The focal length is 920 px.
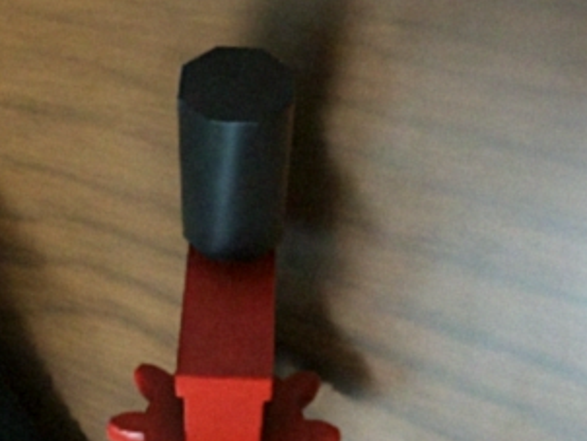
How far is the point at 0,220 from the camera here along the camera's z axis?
0.670 ft

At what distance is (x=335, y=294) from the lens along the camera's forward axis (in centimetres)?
15.9

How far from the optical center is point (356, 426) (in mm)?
167

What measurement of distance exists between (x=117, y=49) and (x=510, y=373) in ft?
0.288

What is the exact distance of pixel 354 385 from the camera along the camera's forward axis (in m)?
0.164

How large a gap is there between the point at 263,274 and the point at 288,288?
0.068ft

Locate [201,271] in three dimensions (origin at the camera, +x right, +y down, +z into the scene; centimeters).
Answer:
(-1.4, 0.8, 14.4)

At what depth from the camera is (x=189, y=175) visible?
0.135m

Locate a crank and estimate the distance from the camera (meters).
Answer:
(220, 403), 0.138 meters

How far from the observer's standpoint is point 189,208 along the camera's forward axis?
140 millimetres

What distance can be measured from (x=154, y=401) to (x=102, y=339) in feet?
0.150

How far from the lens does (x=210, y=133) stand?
124 millimetres

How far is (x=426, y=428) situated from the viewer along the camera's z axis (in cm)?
15.8

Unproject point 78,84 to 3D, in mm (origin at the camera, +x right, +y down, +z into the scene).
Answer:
(-41, -26, 175)
